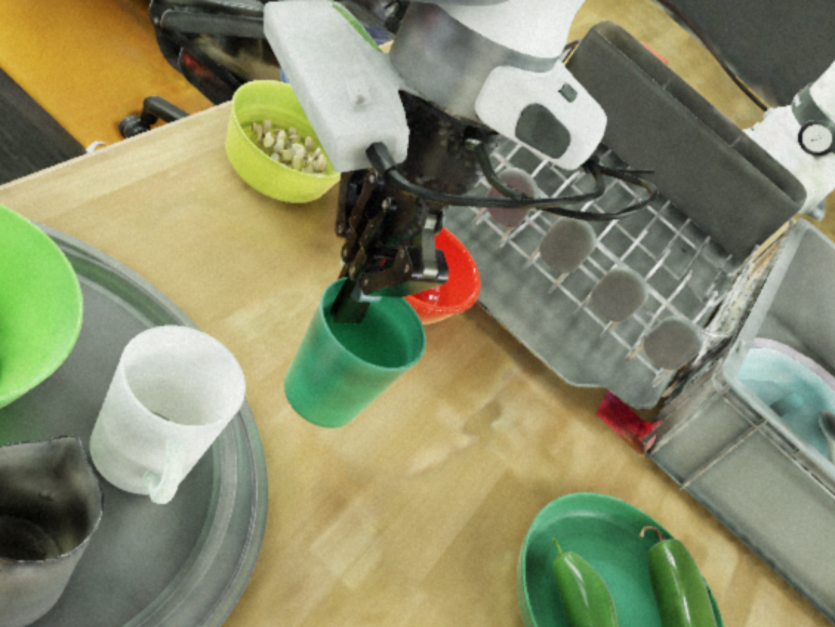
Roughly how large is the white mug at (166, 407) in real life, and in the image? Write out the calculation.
Real span ≈ 10.4 cm
Opposite edges: (126, 490), (204, 333)
Apparent span = √((204 − 126)² + (490 − 333)²) = 175 px
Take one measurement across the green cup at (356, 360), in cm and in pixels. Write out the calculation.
Real span ≈ 6.6 cm
Opposite edges: (303, 336), (397, 379)
Apparent span = √((397 − 303)² + (379 − 336)²) = 103 px
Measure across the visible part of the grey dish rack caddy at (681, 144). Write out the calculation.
Real span ≈ 30.3 cm
Opposite edges: (574, 50), (778, 229)
Apparent span = √((778 − 574)² + (229 − 50)²) = 271 px
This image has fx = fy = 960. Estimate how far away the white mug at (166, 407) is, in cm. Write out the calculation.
Depth = focal length × real span ÷ apparent span = 960 × 10.4 ÷ 175 = 57.1 cm
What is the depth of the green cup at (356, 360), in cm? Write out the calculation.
Depth = focal length × real span ÷ apparent span = 960 × 6.6 ÷ 103 = 61.5 cm
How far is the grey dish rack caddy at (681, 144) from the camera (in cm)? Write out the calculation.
Depth = focal length × real span ÷ apparent span = 960 × 30.3 ÷ 271 = 107.3 cm
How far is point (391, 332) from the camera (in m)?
0.653
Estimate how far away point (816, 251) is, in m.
1.108
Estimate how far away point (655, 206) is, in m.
1.115
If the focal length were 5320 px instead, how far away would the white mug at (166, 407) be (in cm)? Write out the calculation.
Depth = focal length × real span ÷ apparent span = 5320 × 10.4 ÷ 175 = 316.2 cm
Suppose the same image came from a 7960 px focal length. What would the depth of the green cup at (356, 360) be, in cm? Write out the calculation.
Depth = focal length × real span ÷ apparent span = 7960 × 6.6 ÷ 103 = 510.1 cm
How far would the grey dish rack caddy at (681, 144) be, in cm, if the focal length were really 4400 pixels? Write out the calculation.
Depth = focal length × real span ÷ apparent span = 4400 × 30.3 ÷ 271 = 492.0 cm
